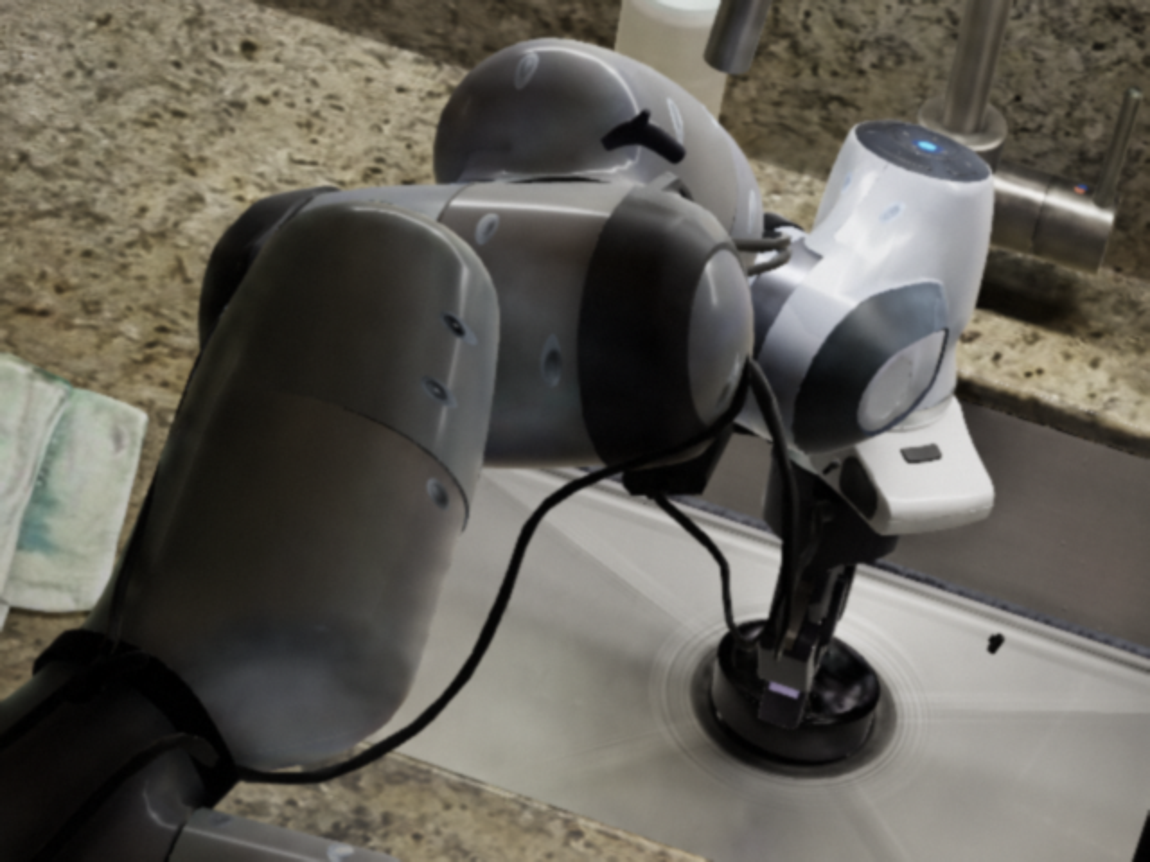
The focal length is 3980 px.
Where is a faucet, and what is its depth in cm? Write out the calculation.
Pixel: (956, 115)
Edges: (952, 58), (996, 69)
Size in the image = √((996 - 952)² + (69 - 58)²) = 45 px
Actual size ≈ 2.4 cm
Distance = focal length × actual size / size in the image = 3980 × 2.4 / 45 = 212.3 cm
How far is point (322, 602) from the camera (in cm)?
133.5
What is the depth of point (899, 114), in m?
2.205
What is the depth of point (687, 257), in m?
1.477
